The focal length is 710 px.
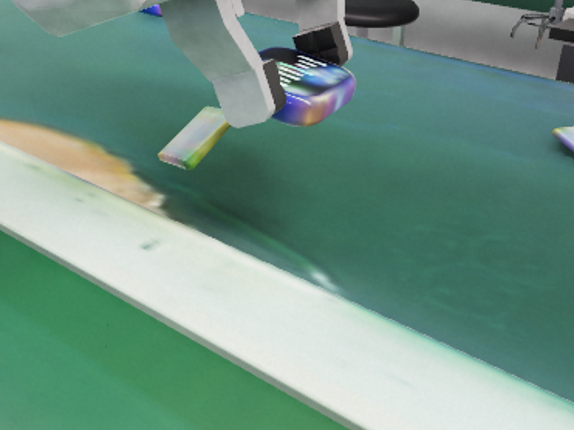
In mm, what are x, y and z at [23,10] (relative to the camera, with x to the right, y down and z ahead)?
(-67, -52, 182)

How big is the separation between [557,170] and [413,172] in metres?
0.069

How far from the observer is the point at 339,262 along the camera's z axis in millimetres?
259

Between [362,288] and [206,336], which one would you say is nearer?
[206,336]

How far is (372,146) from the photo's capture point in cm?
35.5

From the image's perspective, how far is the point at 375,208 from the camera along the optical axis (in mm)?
297

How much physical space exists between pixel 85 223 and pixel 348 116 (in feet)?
0.566

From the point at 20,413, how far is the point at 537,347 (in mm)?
150

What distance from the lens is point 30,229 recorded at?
26.5 centimetres

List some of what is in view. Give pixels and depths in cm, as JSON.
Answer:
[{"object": "side rail", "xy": [389, 389], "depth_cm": 19.5}]

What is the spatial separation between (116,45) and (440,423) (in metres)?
0.393

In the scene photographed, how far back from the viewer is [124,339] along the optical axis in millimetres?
217

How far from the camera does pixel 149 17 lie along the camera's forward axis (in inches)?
22.64

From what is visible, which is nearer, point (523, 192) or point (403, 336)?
point (403, 336)

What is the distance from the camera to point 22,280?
0.242 m

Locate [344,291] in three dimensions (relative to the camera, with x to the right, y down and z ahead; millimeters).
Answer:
(19, 26, 243)

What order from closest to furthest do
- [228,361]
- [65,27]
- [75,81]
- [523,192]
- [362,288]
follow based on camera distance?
[65,27]
[228,361]
[362,288]
[523,192]
[75,81]

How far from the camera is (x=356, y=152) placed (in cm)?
34.7
